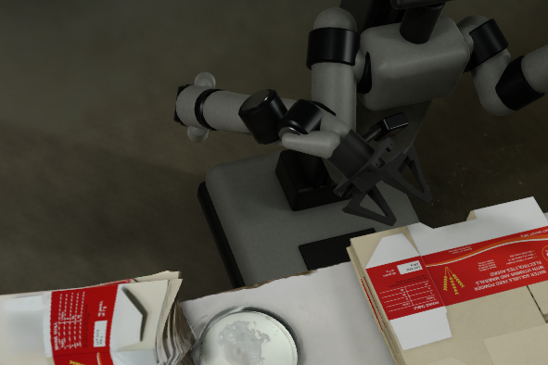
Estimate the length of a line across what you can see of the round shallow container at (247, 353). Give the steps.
Actual size: about 14.8 cm
Edge pixels: (198, 352), (300, 352)
Size in the image = 300 - 198 = 102 px
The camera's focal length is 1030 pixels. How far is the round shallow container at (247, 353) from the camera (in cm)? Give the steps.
Distance = focal length * actual size / size in the image = 1030 * 14.8 / 102 = 149.5 cm
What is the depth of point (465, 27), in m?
1.929
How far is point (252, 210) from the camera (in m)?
2.452
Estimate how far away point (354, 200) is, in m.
1.498
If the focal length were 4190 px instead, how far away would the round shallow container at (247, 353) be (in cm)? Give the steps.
Distance = focal length * actual size / size in the image = 4190 * 14.8 / 102 = 608.0 cm
